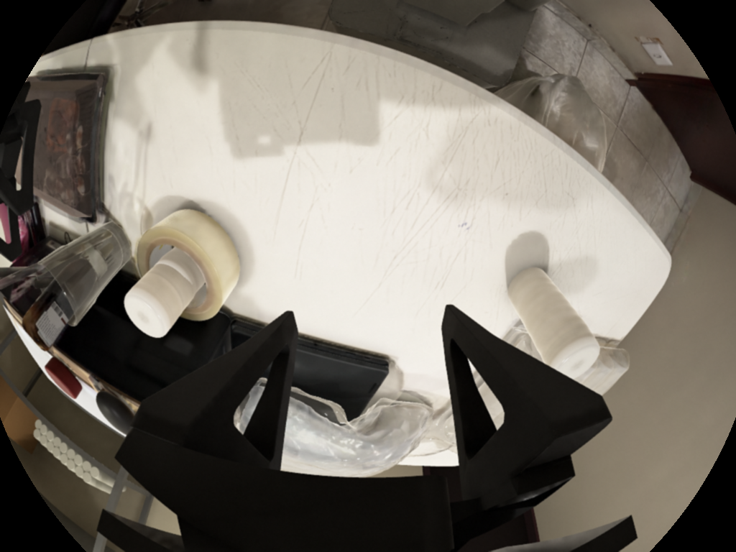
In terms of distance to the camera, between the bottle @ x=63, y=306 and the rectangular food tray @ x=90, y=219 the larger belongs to the rectangular food tray.
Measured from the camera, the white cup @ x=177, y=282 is 207 mm away.
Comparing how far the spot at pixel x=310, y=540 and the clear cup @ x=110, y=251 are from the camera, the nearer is the spot at pixel x=310, y=540.
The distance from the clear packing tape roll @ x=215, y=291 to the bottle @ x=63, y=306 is 196 mm.
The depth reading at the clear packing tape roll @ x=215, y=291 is 233 mm.
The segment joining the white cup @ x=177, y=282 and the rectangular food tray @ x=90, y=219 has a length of 191 mm.
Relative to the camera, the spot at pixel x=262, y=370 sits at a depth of 80 mm.
